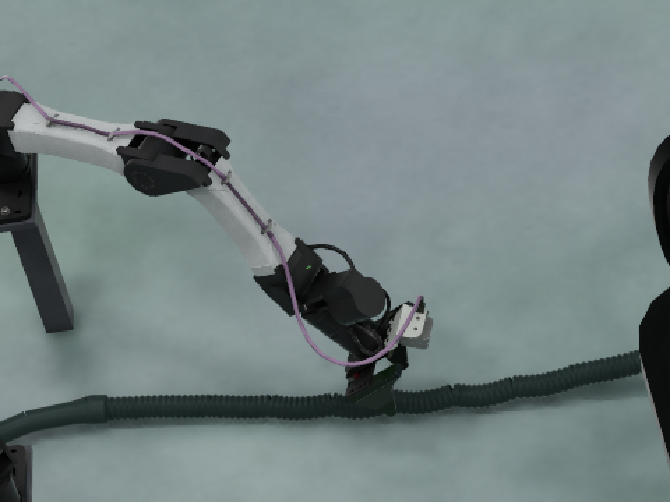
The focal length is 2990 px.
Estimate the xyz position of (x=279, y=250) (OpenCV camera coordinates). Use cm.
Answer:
(-7.6, -0.1, 411.4)

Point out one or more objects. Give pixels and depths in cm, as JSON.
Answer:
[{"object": "dark vacuum hose", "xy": [97, 414], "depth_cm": 437.4}]

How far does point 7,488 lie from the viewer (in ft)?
12.595

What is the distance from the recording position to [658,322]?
377.6 cm

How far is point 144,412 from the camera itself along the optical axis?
14.349 feet

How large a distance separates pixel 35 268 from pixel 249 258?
0.445 metres

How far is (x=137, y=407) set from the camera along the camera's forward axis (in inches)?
172.15

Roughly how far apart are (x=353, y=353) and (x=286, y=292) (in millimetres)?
147

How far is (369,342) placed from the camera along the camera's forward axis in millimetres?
4199

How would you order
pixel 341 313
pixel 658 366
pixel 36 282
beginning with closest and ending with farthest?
pixel 658 366 < pixel 341 313 < pixel 36 282

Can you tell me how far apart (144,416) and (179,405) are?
5.6 cm

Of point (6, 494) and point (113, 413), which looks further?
point (113, 413)

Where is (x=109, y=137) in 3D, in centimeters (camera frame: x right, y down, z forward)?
(-31.0, -15.6, 410.8)

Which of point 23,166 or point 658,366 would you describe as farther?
point 23,166

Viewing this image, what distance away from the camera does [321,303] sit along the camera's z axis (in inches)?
163.81

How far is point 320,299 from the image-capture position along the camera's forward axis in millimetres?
4136

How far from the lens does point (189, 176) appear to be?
402.7 cm

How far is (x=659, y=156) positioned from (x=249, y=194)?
0.645 m
